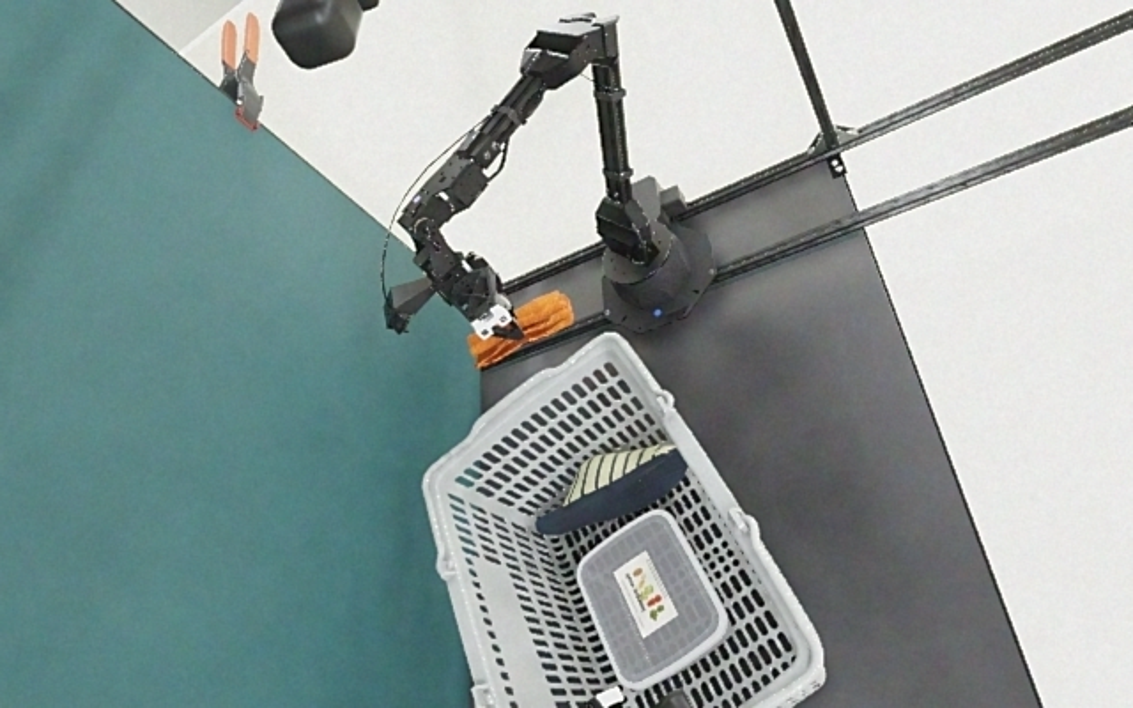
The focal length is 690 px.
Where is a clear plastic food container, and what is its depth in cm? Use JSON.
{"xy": [643, 567], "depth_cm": 87.3}
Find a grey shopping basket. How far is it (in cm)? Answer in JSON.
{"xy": [523, 664], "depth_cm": 79.3}
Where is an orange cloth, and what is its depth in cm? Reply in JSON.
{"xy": [560, 314], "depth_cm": 97.9}
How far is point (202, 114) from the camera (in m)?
0.957
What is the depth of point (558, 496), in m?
1.018
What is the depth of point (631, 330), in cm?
114.5
